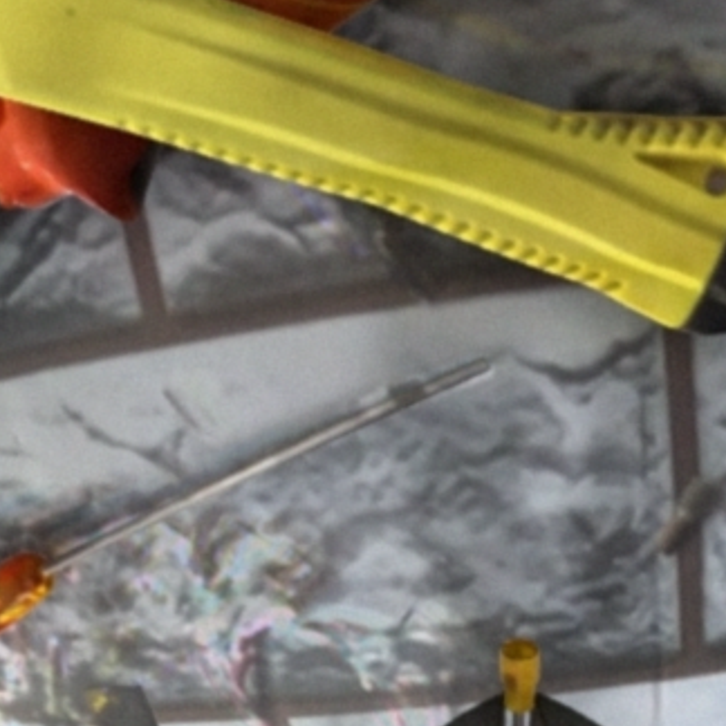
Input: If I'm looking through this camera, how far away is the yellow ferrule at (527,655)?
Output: 0.162 m.
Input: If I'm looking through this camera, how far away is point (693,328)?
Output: 0.139 m.
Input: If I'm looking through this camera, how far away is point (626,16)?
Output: 0.136 m.
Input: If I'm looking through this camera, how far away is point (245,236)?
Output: 0.158 m.
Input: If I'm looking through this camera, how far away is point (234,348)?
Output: 0.164 m.
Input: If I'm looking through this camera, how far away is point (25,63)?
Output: 0.118 m.
